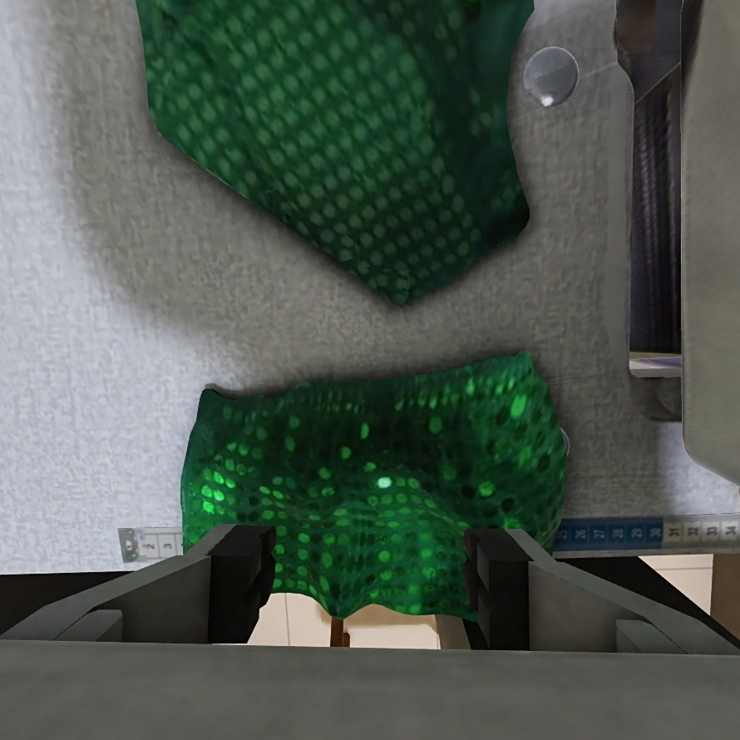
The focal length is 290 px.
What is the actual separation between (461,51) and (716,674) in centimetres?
19.4

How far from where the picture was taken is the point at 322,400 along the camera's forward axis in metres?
0.141

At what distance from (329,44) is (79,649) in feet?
0.608

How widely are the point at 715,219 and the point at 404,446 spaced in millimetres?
146

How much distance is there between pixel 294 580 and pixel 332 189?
0.200 metres

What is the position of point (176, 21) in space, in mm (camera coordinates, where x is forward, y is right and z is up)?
(121, -80, 146)

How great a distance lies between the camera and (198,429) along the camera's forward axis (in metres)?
0.155

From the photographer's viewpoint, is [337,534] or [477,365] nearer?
[477,365]

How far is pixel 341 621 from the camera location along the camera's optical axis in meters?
0.727

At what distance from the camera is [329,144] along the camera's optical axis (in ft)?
0.415

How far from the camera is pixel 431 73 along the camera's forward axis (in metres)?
0.123

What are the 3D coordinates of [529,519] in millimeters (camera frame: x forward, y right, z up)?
(130, 71, -65)

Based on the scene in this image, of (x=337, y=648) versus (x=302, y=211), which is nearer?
(x=337, y=648)

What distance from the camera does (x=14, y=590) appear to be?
24.7 cm

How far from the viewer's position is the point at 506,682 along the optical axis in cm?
2.8

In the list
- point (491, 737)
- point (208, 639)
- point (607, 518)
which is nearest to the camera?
point (491, 737)

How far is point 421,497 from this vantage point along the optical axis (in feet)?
0.454

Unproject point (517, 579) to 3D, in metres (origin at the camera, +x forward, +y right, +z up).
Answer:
(0.062, 0.031, -0.044)

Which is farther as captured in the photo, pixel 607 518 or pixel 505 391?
pixel 607 518

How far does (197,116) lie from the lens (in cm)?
12.5

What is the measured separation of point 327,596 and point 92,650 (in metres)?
0.149

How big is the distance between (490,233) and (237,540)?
6.15 inches

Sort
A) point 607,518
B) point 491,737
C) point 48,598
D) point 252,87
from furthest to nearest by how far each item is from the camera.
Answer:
point 48,598 > point 607,518 > point 252,87 > point 491,737
